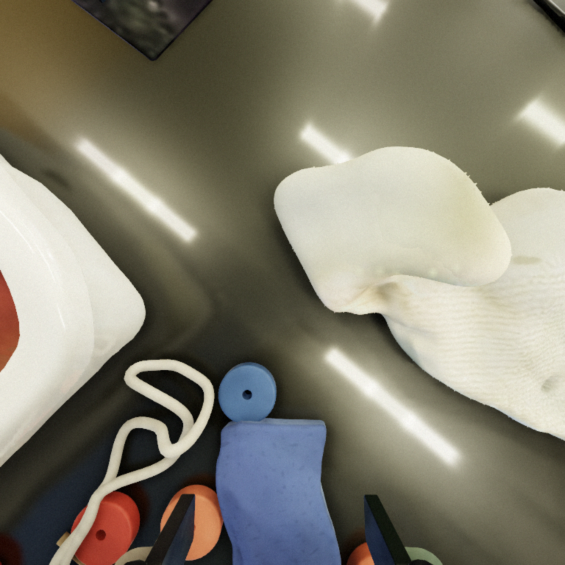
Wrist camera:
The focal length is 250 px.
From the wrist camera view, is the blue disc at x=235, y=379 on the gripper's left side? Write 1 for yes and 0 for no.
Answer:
1
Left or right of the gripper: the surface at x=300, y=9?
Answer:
Right
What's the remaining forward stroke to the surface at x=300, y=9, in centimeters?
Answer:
About 1.8 centimeters
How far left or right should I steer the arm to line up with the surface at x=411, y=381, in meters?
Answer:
0.090 meters to the right
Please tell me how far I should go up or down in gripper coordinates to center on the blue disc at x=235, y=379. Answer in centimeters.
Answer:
5.9 centimeters up
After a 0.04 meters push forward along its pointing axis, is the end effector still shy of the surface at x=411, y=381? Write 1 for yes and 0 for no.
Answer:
0
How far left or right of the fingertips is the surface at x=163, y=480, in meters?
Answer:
0.076 meters to the left
